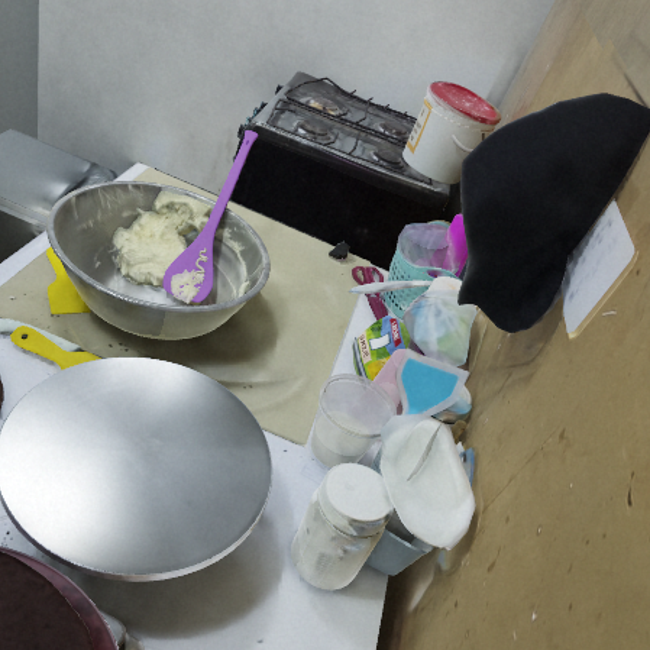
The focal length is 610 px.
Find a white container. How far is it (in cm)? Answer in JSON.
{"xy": [430, 461], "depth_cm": 73.6}
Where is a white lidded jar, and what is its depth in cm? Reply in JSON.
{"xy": [319, 553], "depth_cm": 72.6}
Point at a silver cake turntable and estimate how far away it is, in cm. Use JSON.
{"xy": [184, 498], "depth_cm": 66.8}
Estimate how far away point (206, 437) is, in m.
0.736
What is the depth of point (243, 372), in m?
1.007
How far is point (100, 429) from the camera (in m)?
0.698
